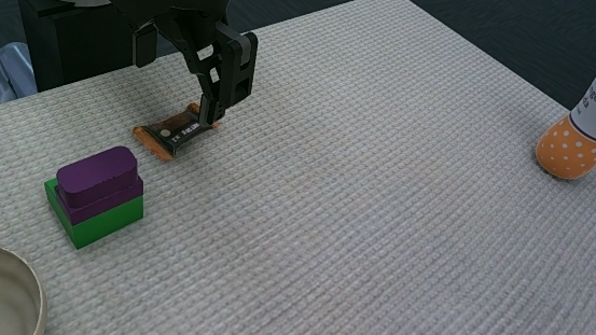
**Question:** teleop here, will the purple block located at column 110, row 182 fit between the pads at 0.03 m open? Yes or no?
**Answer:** No.

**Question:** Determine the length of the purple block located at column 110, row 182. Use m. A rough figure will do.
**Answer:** 0.07 m.

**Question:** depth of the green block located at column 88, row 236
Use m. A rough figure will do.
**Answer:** 0.41 m.

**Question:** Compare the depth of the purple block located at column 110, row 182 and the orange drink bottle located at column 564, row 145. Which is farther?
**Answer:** The orange drink bottle.

